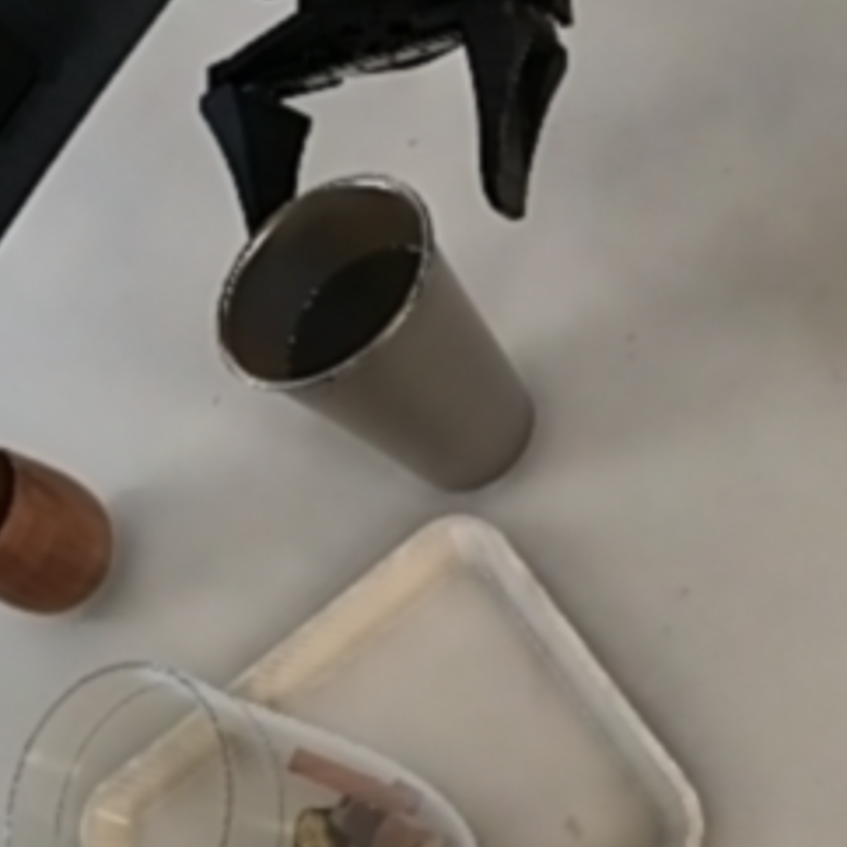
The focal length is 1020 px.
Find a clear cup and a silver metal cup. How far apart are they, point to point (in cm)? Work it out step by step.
Clear cup: pixel (113, 841), depth ~ 28.2 cm
Silver metal cup: pixel (400, 330), depth ~ 33.4 cm
Gap across the image ~ 18.4 cm
Depth gap = 33.4 - 28.2 = 5.2 cm
Total distance = sqrt(gap across the image**2 + depth gap**2) = sqrt(18.4**2 + 5.2**2) = 19.1 cm
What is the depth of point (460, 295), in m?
0.368
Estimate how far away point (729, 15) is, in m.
0.499
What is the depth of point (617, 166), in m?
0.483
